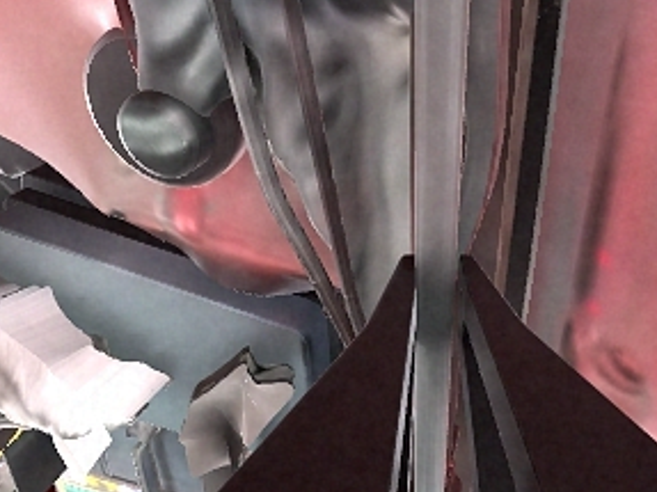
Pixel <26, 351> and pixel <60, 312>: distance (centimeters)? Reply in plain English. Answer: Pixel <26, 351> and pixel <60, 312> are 2.1 centimetres apart.
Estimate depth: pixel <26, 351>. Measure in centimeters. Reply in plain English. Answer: The camera sees pixel <26, 351> at a depth of 27.1 centimetres.
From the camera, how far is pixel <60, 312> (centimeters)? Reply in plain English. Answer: The camera is separated from pixel <60, 312> by 28.5 centimetres.
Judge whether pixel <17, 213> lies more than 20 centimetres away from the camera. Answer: Yes.
